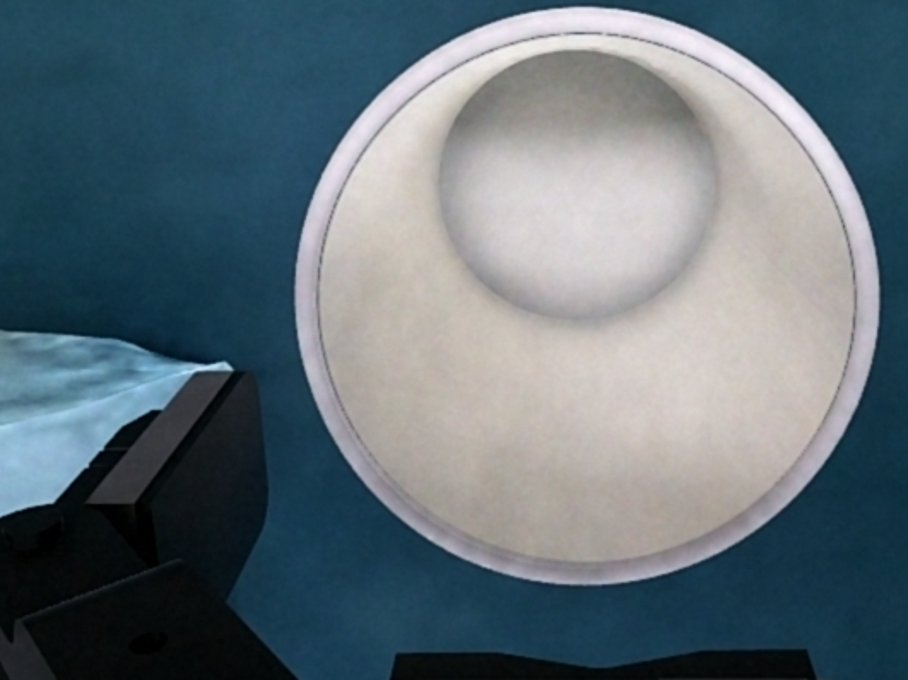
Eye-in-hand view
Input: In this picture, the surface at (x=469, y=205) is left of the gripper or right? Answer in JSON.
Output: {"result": "left"}
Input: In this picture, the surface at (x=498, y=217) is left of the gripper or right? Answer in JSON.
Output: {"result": "left"}
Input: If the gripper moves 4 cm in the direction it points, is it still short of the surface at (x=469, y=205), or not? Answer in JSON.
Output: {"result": true}
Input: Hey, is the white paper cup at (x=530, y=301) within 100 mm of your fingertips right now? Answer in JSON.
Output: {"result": true}
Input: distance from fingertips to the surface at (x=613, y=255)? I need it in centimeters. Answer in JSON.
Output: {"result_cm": 6.8}
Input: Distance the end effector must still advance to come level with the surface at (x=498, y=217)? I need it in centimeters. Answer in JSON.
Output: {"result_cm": 6.8}
